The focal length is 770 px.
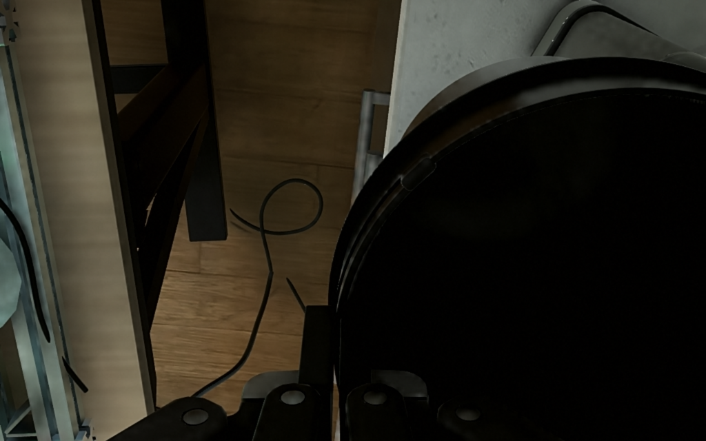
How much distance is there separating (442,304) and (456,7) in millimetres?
336

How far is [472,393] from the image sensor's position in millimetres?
153

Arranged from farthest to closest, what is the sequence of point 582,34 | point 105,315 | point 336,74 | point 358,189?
point 336,74 → point 358,189 → point 105,315 → point 582,34

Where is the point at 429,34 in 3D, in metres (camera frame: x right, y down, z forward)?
(0.058, -0.141, 0.580)

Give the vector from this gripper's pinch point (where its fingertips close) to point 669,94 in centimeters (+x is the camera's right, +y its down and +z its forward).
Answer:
(7.1, -5.8, -3.6)

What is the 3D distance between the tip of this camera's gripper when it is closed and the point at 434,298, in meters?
0.106

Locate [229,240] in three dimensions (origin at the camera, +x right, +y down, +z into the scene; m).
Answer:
(-0.266, 0.044, 1.646)

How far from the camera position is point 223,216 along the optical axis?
4.939 ft

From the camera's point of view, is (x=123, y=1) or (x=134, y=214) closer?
(x=134, y=214)

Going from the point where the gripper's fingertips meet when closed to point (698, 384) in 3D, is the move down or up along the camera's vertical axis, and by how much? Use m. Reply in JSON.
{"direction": "down", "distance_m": 0.021}

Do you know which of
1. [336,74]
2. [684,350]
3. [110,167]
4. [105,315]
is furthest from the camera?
[336,74]

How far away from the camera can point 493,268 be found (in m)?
0.294

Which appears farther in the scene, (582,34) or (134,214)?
(134,214)

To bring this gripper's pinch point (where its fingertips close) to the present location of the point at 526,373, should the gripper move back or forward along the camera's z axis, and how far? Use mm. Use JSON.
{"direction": "forward", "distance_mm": 82}

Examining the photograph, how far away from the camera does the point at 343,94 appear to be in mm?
1523

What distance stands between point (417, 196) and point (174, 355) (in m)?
1.568

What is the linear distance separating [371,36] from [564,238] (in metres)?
1.246

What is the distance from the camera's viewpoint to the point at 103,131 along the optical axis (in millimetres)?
735

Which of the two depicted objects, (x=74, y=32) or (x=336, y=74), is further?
(x=336, y=74)

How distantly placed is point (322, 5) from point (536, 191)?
124.7 centimetres

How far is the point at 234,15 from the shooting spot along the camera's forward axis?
4.797 feet

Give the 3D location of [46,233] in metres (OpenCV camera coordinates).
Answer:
(-0.303, 0.013, 0.756)

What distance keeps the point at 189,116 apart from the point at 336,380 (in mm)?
1084

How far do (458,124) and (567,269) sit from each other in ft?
0.441

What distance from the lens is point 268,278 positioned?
1.668 meters

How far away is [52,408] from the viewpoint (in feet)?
2.677

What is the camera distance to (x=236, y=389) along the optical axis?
1795 millimetres
